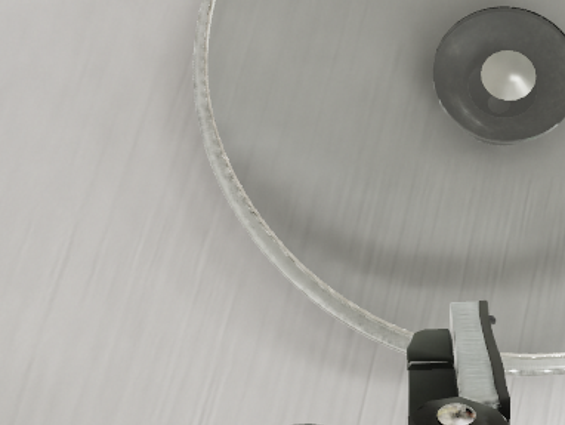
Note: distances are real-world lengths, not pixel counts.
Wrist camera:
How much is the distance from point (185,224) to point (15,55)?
about 11.2 cm
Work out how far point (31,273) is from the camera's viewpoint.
about 40.0 cm
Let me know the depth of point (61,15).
about 43.5 cm
